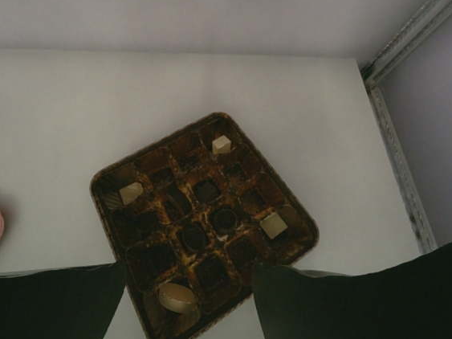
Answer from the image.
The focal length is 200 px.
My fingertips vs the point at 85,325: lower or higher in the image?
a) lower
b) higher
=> b
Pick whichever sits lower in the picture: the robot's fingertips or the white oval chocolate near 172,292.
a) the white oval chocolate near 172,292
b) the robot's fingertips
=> a
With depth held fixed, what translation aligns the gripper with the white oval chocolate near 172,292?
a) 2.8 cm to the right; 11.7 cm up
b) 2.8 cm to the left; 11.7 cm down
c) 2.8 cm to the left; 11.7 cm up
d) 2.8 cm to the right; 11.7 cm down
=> b
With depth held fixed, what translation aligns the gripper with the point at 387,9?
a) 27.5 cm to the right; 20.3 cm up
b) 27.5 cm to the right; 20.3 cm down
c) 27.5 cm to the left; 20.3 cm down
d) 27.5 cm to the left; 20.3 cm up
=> a
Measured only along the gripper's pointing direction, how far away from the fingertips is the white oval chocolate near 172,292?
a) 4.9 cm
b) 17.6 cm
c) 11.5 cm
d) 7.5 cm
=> d
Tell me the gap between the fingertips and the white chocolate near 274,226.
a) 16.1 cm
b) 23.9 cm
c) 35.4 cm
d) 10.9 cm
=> a
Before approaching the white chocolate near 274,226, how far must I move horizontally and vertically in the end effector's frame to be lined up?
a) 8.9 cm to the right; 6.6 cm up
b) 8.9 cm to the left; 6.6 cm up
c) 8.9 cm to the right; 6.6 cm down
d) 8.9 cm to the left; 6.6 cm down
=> c
